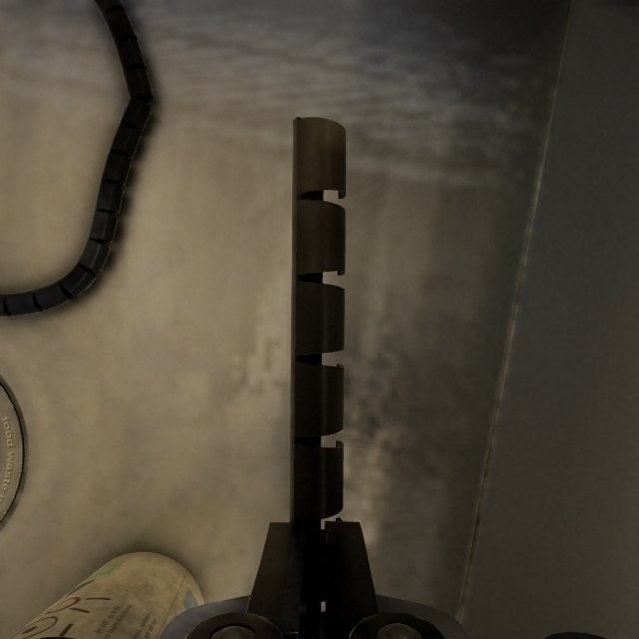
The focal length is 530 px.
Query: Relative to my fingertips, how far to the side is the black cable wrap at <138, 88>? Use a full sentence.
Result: The left/right displacement of the black cable wrap at <138, 88> relative to the tool tip is 83 millimetres to the left.
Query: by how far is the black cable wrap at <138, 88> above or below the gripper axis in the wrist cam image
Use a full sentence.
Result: In the wrist camera image, the vertical offset of the black cable wrap at <138, 88> from the gripper's pointing line is 157 millimetres up.
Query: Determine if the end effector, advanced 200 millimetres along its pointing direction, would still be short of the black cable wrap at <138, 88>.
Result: no
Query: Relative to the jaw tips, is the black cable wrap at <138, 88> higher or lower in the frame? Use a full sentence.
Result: In the frame, the black cable wrap at <138, 88> appears higher than the jaw tips.
